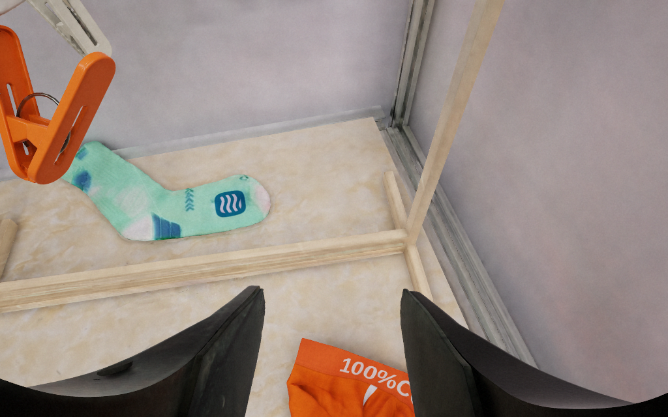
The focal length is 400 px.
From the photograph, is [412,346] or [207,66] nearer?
[412,346]

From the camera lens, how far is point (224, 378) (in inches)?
3.92

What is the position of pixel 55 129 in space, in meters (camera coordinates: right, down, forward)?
(-0.090, -0.025, 0.131)

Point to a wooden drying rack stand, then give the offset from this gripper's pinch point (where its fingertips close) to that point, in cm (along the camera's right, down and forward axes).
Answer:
(100, 282), offset (-30.6, 7.0, 38.7)

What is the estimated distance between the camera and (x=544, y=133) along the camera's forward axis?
46.1 cm

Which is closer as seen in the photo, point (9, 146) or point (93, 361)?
point (9, 146)

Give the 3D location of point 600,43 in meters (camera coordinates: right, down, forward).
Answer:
(0.242, -0.150, 0.367)

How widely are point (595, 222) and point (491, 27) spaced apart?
0.772ft

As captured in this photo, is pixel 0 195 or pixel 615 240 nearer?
pixel 615 240

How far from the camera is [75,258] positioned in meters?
0.597

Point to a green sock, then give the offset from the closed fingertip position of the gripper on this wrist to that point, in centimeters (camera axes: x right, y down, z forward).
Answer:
(231, 202), offset (-16.4, -3.7, 50.9)

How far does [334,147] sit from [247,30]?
0.792ft

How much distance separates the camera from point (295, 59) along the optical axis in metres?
0.683

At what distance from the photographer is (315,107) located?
77.8cm

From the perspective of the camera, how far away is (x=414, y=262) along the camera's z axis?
57.3 cm

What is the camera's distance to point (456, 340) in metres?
0.097

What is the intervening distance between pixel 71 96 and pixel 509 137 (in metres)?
0.507

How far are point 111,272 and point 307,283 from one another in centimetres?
26.0

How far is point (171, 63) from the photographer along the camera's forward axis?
631 mm
